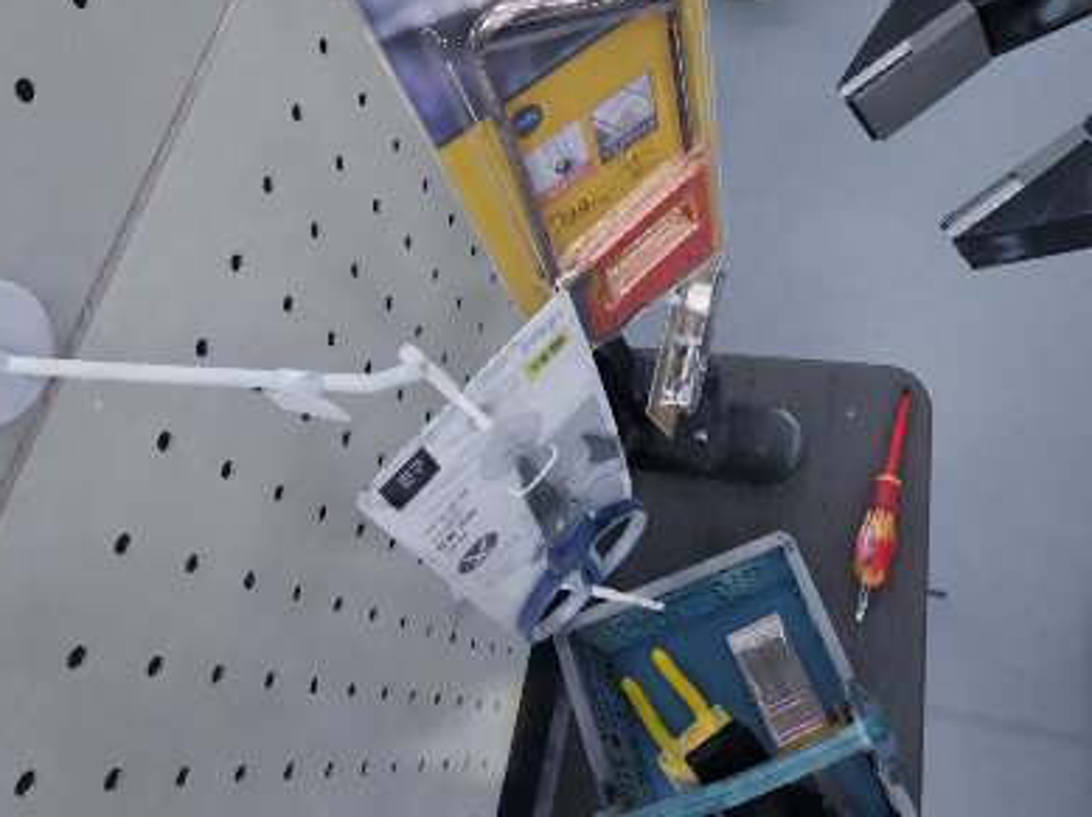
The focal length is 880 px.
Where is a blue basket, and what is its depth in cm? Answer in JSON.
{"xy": [708, 666], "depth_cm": 77.7}
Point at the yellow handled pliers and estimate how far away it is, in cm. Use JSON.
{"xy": [691, 739], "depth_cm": 75.2}
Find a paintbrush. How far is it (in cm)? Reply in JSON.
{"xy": [778, 708], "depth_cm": 73.7}
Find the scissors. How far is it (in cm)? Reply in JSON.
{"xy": [565, 481], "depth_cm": 29.6}
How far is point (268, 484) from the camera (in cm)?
29.4
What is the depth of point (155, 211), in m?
0.24
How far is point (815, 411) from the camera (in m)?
0.86
